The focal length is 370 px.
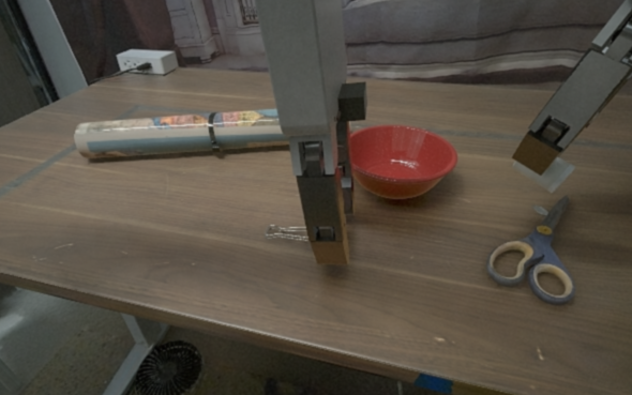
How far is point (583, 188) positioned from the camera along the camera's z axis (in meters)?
0.54

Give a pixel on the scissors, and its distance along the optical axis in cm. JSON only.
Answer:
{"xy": [537, 251], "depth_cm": 42.3}

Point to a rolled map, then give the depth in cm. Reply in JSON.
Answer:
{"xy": [96, 140], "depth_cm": 59.7}

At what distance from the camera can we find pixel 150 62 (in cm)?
97.2

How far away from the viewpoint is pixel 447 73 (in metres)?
0.88

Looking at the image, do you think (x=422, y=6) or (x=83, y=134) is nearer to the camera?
(x=83, y=134)

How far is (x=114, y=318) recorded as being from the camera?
1394mm

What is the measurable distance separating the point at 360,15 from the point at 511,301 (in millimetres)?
708

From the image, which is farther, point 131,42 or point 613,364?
point 131,42

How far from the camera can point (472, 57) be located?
84.2 centimetres

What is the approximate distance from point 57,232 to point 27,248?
1.44 inches

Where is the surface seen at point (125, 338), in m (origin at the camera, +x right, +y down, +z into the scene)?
(-0.685, 0.509, 1.324)

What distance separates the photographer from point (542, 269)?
0.41 metres

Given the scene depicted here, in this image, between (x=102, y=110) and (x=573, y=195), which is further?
(x=102, y=110)

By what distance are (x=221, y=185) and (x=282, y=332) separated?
0.28m

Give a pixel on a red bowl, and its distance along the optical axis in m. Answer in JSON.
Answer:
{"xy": [376, 167], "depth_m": 0.591}

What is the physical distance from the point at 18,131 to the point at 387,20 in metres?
0.81

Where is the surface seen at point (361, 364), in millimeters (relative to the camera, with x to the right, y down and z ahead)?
(42, 153, 343)

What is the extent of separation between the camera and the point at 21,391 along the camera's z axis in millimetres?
1174

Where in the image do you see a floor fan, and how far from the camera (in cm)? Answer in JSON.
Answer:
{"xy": [158, 388], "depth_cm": 110.3}

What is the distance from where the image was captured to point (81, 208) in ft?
1.71
